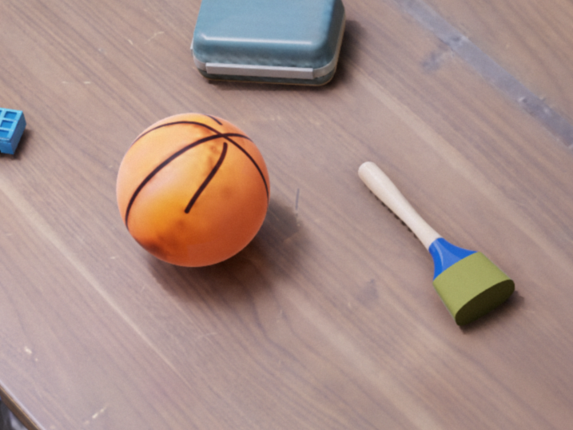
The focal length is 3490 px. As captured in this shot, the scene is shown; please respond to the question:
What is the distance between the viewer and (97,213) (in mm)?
2730

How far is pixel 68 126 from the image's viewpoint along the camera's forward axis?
2792mm

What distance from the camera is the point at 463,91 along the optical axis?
2.768 metres

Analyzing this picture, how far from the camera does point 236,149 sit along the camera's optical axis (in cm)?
262.0

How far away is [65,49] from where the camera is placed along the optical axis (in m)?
2.846

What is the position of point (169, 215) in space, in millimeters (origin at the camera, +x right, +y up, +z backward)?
(-87, 0, -2604)

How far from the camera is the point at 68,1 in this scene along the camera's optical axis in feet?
9.451

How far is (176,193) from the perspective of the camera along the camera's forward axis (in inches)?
102.34

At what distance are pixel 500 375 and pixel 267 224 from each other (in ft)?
0.778

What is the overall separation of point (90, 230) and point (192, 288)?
104mm

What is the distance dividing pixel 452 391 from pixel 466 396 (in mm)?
11

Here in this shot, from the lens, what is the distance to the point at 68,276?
8.834 ft

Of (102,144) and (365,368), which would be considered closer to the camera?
(365,368)

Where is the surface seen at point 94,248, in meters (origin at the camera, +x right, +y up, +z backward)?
(-0.149, -0.026, -2.708)

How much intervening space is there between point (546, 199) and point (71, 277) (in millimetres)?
371
